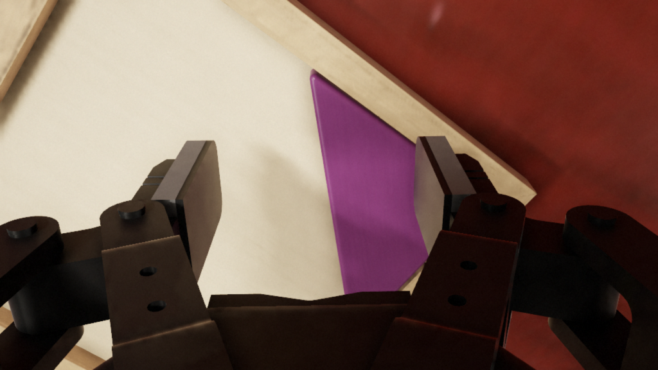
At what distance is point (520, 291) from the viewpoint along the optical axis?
0.114m

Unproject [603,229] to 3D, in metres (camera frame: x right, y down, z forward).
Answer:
(0.048, 0.008, 0.106)

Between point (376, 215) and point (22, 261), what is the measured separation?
11.2 centimetres

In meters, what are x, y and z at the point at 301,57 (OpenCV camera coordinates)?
(-0.008, -0.036, 0.170)

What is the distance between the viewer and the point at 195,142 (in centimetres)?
15.1

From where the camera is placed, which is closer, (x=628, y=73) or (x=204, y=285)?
(x=628, y=73)

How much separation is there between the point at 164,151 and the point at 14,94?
0.154ft

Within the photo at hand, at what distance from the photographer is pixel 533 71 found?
0.185 m

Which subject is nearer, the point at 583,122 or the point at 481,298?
the point at 481,298

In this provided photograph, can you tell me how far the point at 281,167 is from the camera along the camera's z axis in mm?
193

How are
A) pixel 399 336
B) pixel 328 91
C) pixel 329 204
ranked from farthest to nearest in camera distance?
1. pixel 329 204
2. pixel 328 91
3. pixel 399 336

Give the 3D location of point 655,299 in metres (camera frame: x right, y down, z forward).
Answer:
(0.048, 0.017, 0.088)

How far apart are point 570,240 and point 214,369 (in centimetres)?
7.2

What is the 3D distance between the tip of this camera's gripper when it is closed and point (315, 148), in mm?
35

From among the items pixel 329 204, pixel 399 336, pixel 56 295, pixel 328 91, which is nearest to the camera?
pixel 399 336

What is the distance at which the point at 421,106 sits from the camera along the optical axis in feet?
0.577

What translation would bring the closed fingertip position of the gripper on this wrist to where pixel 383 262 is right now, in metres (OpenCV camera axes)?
(0.021, 0.027, 0.041)

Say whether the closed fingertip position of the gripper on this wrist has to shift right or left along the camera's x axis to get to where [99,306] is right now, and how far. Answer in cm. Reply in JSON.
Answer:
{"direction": "left", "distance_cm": 4.0}

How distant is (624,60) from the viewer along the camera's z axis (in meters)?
0.184

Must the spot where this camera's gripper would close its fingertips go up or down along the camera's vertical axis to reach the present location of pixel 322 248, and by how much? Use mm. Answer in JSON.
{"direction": "down", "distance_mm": 24}

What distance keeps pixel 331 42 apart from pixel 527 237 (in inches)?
3.24

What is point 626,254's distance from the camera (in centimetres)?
9.9

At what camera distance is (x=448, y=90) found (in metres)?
0.187

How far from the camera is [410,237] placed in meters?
0.194

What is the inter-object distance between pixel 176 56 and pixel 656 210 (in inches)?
6.53

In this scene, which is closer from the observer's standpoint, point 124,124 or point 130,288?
point 130,288

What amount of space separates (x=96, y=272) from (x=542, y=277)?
8.3 centimetres
